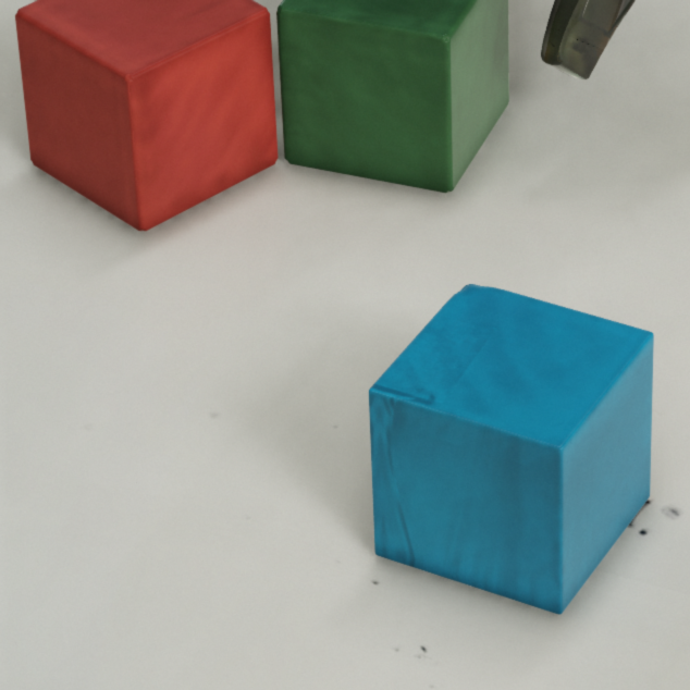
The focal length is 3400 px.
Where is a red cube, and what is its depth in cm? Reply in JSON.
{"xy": [132, 106], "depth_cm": 88.8}
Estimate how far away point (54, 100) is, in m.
0.916
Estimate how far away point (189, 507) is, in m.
0.820
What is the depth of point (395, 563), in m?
0.802
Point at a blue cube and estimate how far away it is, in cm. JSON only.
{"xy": [485, 415], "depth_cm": 76.5}
